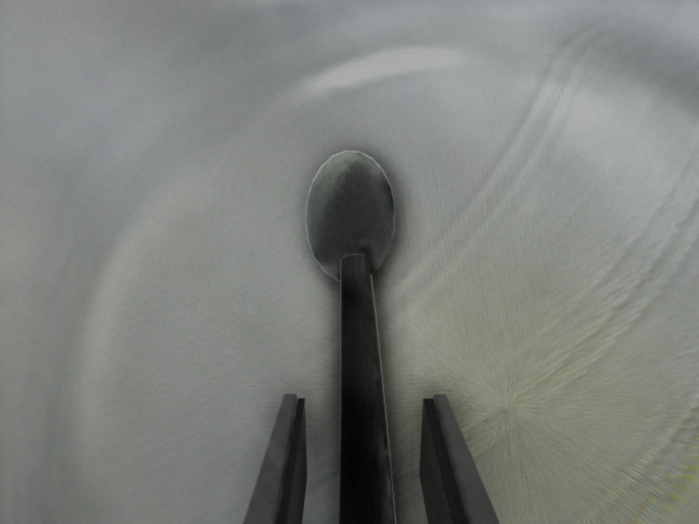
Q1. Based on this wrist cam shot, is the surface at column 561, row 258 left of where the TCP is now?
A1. no

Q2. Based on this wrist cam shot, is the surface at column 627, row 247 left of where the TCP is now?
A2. no

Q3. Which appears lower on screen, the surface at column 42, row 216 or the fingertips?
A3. the fingertips

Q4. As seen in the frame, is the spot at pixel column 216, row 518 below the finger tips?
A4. yes

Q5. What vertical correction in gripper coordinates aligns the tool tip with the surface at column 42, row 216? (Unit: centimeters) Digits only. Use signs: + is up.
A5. 6.1

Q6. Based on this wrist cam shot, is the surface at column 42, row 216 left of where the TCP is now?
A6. yes

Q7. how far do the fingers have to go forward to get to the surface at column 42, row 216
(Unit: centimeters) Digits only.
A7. 3.6

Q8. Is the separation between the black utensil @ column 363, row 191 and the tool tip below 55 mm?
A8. no

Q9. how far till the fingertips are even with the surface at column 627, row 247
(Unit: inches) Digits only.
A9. 1.9

